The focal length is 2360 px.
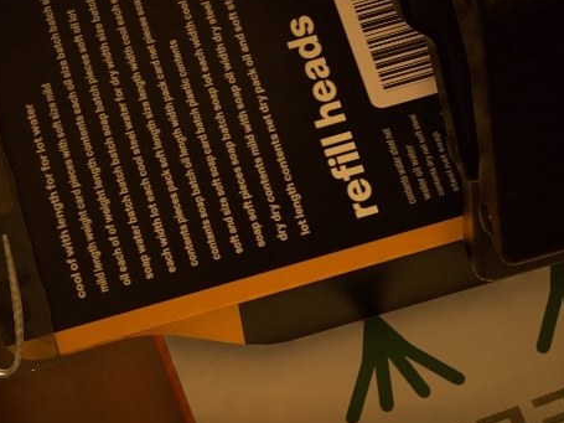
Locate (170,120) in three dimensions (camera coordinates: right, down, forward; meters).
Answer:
(-0.020, -0.016, 0.419)

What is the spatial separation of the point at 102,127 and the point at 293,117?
0.111ft

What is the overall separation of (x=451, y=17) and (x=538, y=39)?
4.3 cm

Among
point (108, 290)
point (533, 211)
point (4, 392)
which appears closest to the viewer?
point (533, 211)

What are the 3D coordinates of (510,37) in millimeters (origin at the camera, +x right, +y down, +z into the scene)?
(30, -23, 313)

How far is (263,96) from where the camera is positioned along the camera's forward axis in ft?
1.378

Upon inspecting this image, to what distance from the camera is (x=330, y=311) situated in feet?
1.359

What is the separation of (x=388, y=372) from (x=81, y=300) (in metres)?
0.056

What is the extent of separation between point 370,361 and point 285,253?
27mm

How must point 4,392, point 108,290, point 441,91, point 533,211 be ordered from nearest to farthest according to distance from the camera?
point 533,211 → point 441,91 → point 108,290 → point 4,392

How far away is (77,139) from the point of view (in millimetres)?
418

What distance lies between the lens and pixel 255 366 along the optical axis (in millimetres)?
418

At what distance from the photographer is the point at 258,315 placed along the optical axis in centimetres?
40.8

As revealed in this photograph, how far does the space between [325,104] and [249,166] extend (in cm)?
1.8

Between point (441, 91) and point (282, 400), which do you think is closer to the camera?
point (441, 91)

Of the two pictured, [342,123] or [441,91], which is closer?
[441,91]

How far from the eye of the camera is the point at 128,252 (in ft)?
1.335

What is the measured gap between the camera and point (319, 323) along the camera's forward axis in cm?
41.7

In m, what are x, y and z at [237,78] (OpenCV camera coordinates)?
(-0.008, -0.024, 0.422)

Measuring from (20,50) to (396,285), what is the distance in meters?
0.081

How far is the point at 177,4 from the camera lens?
43.0 centimetres

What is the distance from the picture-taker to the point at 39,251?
16.07 inches
